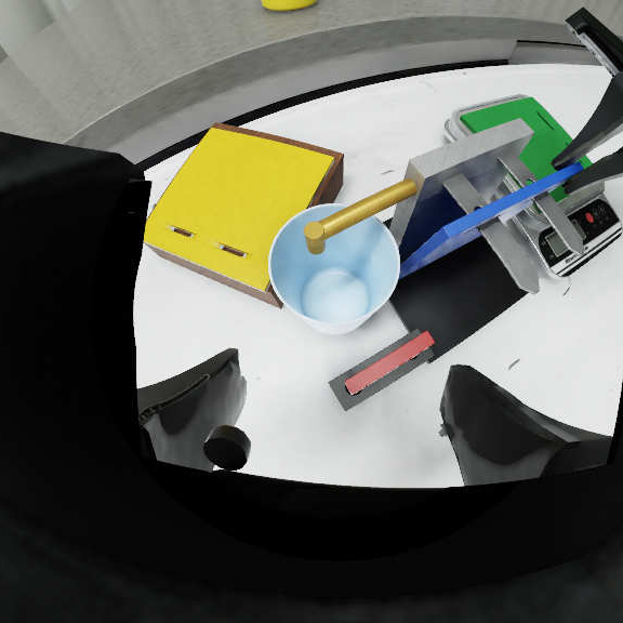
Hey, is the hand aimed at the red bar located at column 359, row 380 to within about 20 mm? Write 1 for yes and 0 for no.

0

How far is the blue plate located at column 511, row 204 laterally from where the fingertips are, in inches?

right 3.2 in

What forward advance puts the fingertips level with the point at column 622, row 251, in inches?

7.6 in

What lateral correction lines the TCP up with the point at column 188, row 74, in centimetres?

left 14.0 cm

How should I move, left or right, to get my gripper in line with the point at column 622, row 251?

right

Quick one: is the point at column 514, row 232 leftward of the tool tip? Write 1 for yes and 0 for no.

0

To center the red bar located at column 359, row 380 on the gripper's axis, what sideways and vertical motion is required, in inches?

right 0.3 in / down 1.4 in

